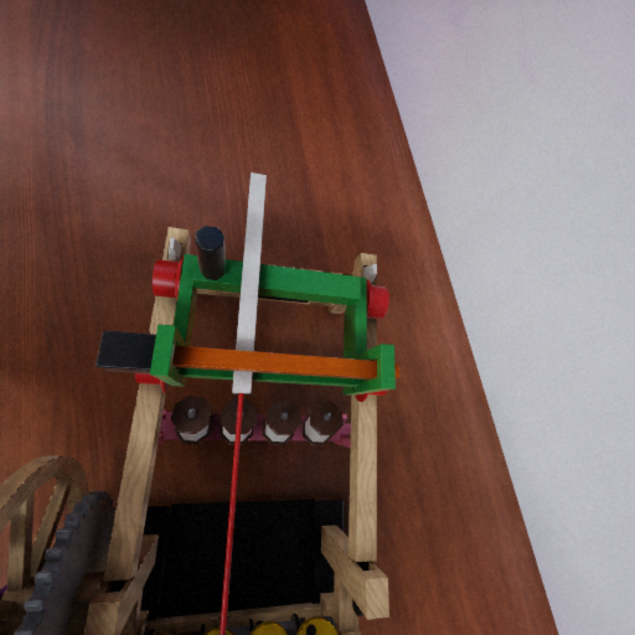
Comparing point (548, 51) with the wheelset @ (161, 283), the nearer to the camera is the wheelset @ (161, 283).
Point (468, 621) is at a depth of 32.6 cm.
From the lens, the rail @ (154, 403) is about 21.9 cm away.
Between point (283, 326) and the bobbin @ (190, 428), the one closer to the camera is the bobbin @ (190, 428).
